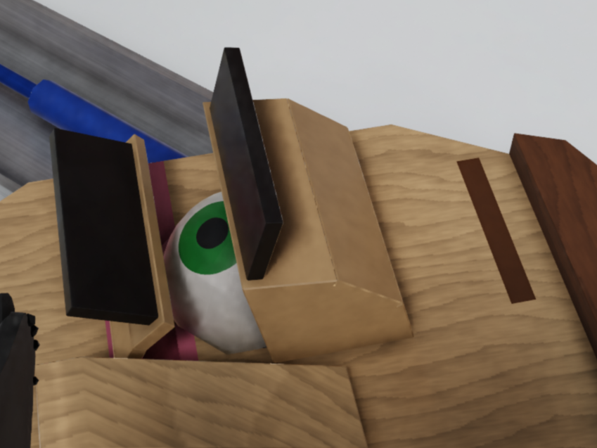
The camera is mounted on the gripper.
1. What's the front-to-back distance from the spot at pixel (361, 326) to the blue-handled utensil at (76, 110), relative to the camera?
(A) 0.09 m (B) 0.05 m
A
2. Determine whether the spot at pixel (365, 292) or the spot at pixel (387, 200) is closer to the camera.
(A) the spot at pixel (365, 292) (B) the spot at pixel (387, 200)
A
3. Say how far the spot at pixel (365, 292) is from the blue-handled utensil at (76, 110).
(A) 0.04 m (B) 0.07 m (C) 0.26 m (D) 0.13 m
D
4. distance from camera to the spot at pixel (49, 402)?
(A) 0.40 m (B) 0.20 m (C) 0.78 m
B
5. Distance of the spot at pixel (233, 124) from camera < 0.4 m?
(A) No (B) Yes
B
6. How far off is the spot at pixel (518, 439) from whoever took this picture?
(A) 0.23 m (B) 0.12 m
A
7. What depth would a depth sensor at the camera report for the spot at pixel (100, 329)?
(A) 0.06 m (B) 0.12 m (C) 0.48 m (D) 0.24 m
D
